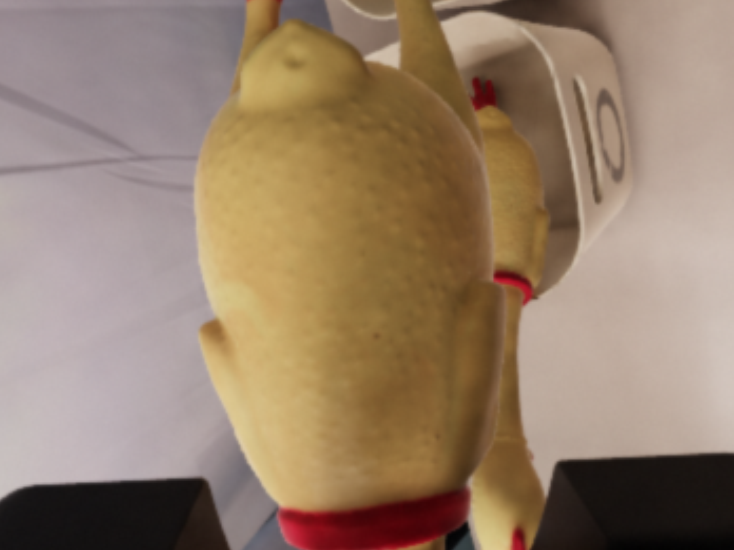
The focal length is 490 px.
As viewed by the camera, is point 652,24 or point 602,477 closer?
point 602,477

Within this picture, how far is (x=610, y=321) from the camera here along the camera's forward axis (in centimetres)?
43.7

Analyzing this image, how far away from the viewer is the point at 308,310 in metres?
0.107

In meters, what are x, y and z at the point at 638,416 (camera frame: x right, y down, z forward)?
(0.245, 0.127, 0.452)

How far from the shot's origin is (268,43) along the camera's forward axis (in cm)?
10.9

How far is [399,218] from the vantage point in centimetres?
10.8

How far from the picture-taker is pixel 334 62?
10.8 centimetres

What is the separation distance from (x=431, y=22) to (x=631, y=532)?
0.565ft

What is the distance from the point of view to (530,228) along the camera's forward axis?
296mm

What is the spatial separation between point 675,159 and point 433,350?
34.0 cm

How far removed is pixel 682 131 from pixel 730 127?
2.8cm

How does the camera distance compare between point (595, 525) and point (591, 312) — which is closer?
point (595, 525)

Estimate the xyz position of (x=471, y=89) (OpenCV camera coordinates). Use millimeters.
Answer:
(92, -166, 437)

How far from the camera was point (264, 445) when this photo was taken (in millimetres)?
122

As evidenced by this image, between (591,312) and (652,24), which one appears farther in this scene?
(591,312)

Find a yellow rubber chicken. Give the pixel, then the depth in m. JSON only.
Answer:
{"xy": [340, 167], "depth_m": 0.105}

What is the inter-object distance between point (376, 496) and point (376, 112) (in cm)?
8.6

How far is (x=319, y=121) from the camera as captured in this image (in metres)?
0.105
